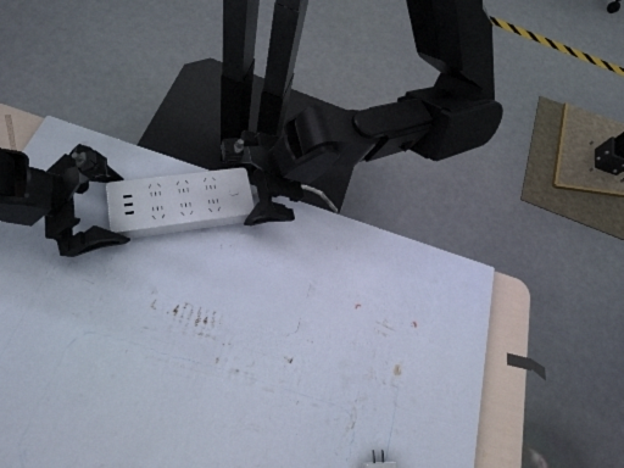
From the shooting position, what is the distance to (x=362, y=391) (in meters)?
0.655

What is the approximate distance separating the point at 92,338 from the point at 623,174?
2.091 metres

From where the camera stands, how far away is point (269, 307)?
0.677 metres

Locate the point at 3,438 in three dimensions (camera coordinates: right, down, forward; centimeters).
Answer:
(-38.1, 25.2, 55.1)

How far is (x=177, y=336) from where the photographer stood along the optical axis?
63.5cm

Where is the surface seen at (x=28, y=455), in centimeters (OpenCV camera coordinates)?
(-34.8, 27.2, 55.0)

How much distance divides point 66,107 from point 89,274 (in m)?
1.150

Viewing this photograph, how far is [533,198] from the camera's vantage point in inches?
69.57

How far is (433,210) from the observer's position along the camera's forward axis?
1.665 m

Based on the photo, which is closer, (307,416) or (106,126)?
(307,416)

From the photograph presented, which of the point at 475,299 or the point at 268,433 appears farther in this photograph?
the point at 475,299

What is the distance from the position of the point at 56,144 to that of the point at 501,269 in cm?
144.9

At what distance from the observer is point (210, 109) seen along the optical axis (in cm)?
135.0

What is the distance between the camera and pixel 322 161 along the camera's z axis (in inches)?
23.83

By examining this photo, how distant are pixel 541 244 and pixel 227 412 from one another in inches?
58.46

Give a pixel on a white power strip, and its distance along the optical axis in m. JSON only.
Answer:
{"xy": [144, 196], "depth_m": 0.678}

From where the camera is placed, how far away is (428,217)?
1.649m
